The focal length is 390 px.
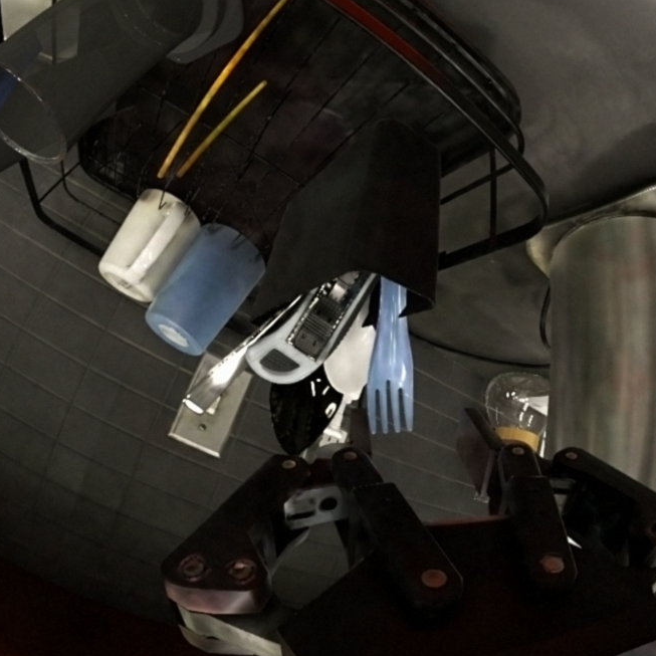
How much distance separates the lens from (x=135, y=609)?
1.144ft

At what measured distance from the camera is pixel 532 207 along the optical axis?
28.7cm

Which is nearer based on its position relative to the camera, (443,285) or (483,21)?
(483,21)

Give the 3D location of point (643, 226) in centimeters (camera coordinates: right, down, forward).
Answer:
(22.6, -7.3, 21.0)

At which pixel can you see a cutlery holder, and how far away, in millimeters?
(363, 213), 184 millimeters

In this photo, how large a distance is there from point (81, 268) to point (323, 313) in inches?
14.11

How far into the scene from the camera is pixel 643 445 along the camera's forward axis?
165 mm

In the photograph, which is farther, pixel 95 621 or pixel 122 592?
pixel 122 592

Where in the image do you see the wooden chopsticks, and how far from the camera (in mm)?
(219, 80), 228 mm

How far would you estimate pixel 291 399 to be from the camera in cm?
29.5

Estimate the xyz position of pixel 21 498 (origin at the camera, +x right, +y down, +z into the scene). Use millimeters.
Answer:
(-354, 194, 323)

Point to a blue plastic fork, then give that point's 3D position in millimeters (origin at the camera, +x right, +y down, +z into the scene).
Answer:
[399,361], at (42, 20, 227)

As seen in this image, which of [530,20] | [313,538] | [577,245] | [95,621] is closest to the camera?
[530,20]

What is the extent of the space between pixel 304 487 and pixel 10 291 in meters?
0.461

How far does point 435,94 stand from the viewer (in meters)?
0.213

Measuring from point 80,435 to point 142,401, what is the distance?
0.283 ft

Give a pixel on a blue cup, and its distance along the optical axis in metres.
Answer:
(219, 278), 0.373 metres

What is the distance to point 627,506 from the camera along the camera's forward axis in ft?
0.262

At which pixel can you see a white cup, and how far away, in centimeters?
(153, 240), 32.3 centimeters

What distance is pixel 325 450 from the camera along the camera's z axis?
12.9cm

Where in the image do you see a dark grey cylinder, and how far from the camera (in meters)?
(68, 66), 0.103 meters

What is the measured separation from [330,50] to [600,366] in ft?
0.872

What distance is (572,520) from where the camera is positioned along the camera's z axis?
103mm
